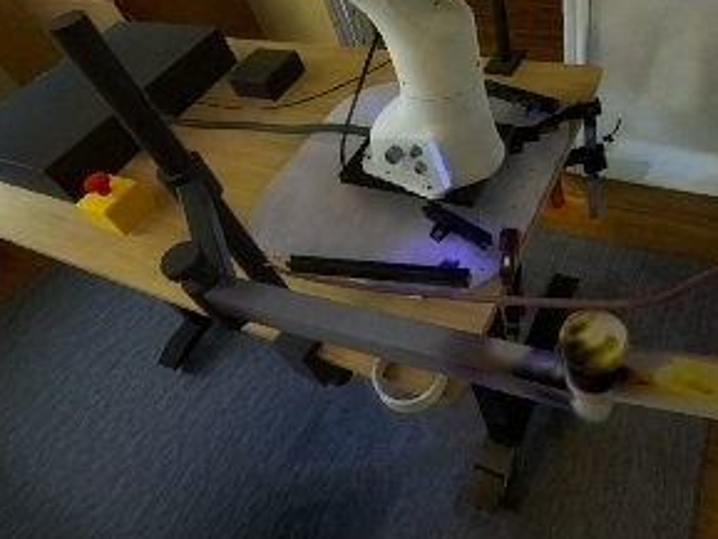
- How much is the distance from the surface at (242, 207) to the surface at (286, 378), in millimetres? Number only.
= 810
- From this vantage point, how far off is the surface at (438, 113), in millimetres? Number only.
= 654
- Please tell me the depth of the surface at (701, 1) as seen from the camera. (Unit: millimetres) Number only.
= 1103
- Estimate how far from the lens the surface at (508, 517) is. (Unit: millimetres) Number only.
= 1166
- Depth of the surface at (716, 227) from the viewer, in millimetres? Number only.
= 1412
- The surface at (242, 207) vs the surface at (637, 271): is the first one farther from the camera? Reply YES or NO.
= NO
